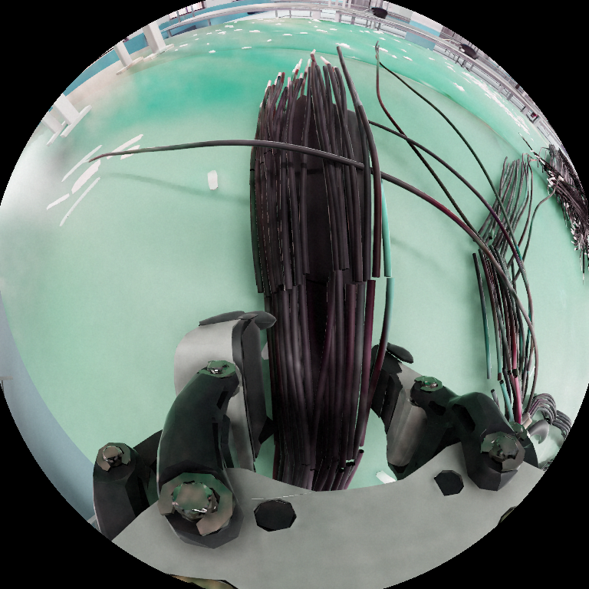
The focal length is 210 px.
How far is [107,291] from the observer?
4.48 inches

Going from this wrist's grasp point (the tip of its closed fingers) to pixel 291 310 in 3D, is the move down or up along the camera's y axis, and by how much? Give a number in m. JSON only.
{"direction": "up", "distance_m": 0.027}

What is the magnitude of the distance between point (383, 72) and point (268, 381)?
0.40 meters

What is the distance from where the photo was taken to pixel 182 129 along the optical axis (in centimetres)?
13.8

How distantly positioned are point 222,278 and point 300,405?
0.258 feet

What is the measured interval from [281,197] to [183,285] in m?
0.08

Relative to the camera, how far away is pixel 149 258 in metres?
0.12

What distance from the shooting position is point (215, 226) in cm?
12.0

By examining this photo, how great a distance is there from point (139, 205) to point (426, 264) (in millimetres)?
211

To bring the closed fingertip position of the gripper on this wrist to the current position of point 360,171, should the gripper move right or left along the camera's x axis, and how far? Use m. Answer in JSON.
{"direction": "right", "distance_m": 0.017}

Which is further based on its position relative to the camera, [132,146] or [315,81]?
[132,146]

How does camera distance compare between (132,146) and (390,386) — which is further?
(132,146)

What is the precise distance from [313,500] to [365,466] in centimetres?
11.8

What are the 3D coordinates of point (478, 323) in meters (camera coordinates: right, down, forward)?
(0.130, 0.020, 0.110)

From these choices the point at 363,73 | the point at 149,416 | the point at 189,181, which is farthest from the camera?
the point at 363,73

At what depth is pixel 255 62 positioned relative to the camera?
6.48 inches

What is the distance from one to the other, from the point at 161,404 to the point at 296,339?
0.10 m

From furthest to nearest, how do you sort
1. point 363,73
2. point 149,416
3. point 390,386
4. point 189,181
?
point 363,73 → point 189,181 → point 149,416 → point 390,386

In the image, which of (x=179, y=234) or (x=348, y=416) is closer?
(x=348, y=416)

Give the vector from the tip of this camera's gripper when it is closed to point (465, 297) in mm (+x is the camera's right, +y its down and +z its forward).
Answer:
(106, -31, 12)

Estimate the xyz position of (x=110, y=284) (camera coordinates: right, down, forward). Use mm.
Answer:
(-136, -7, 115)

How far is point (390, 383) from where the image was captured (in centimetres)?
6.8

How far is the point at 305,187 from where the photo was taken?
0.08 m

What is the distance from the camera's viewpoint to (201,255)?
11.7 cm

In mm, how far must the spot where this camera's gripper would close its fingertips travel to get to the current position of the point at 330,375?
30

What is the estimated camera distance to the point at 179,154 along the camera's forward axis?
13.2cm

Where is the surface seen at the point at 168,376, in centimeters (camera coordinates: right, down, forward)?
(-7.6, 4.9, 10.6)
